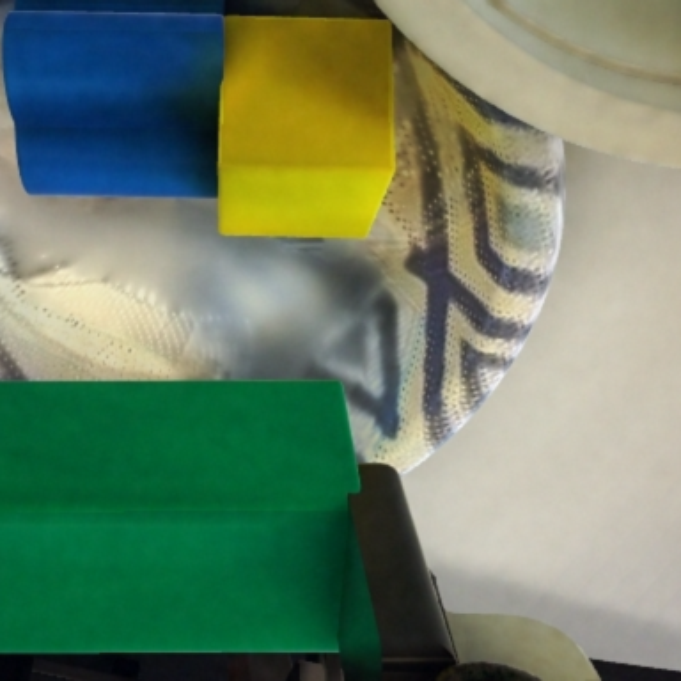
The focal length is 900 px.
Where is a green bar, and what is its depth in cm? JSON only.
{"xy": [98, 536], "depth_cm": 10.2}
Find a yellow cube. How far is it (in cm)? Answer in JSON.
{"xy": [291, 156], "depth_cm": 15.1}
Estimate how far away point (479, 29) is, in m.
0.123
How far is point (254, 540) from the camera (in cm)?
10.3
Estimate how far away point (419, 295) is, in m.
0.198
